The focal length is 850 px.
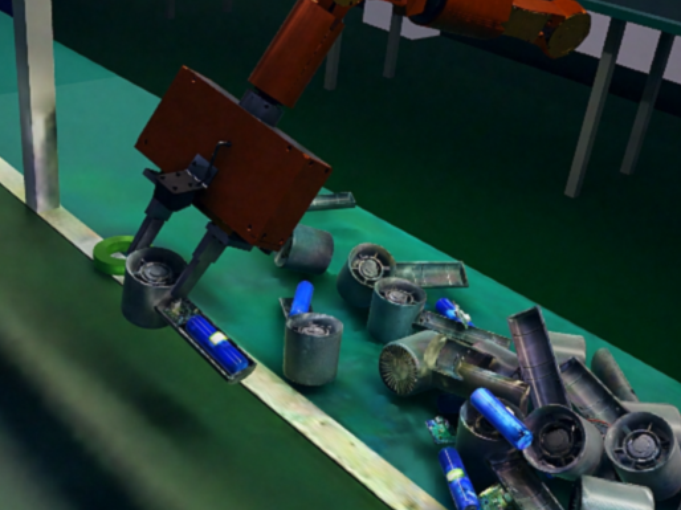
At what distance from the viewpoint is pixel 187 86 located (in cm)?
71.4

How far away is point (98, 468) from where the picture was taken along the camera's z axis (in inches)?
26.72

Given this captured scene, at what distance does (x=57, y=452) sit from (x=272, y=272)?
35.1 centimetres

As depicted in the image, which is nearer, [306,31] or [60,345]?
[306,31]

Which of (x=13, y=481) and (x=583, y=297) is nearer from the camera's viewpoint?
(x=13, y=481)

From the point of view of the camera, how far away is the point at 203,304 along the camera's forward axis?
0.898 meters

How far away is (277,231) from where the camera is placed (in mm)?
682

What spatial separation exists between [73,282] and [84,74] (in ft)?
2.276

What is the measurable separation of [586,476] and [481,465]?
0.267 feet

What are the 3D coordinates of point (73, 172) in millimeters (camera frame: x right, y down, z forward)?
(-360, -111, 1137)

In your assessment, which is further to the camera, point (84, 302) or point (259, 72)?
point (84, 302)

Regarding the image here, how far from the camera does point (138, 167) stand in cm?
117.6

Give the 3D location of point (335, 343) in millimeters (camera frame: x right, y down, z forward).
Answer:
(-4, 81, 780)

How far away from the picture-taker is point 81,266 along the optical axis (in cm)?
93.7

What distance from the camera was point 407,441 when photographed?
749 mm

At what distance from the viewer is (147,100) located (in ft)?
4.629

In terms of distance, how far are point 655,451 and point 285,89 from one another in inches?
16.05
